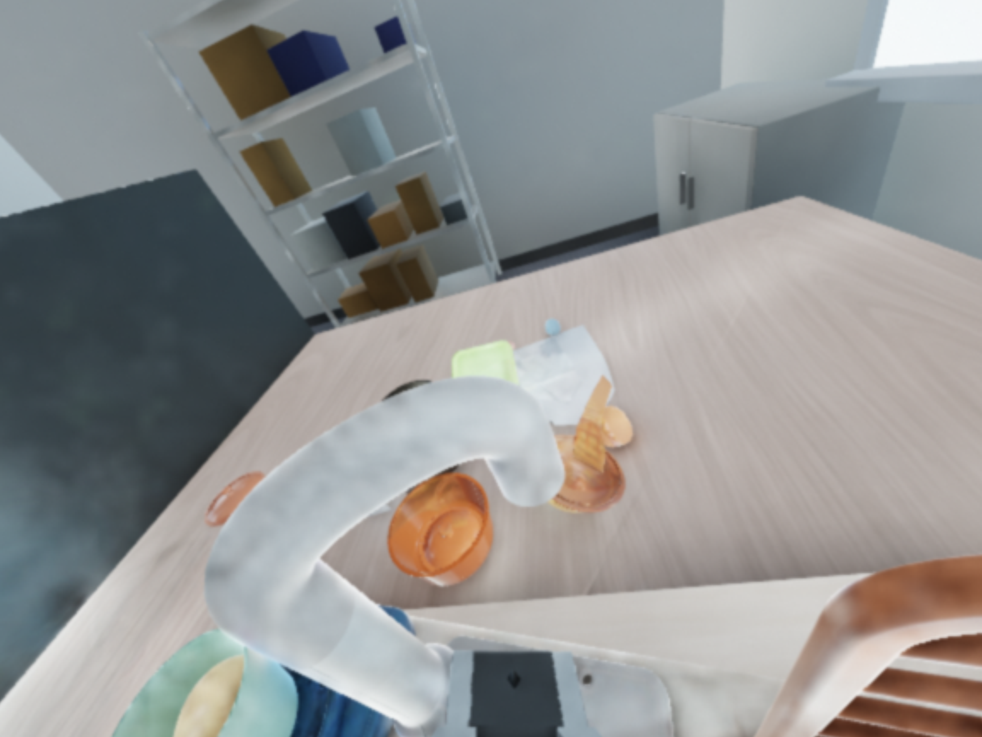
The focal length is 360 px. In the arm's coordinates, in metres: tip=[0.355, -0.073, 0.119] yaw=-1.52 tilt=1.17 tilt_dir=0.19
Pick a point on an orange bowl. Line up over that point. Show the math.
Orange bowl: pixel (433, 500)
Where the gripper would land: (564, 722)
Offset right in the image: about -0.123 m
Offset up in the image: about 0.180 m
Image right, in the arm's axes = (cos(yaw), sin(yaw)) = (cos(-1.52), sin(-1.52)) = (0.051, -0.999)
Image up, in the arm's axes = (-sin(yaw), cos(yaw)) = (0.999, 0.051)
Move = offset right * image right + offset up * image up = -0.123 * (0.051, -0.999) + 0.180 * (0.999, 0.051) = (0.174, 0.132) m
New position = tip + move = (0.355, -0.073) + (0.174, 0.132) = (0.529, 0.059) m
Length of the move = sqrt(0.174^2 + 0.132^2) = 0.218 m
Lined up already (within 0.02 m)? 0.218 >= 0.02, so no
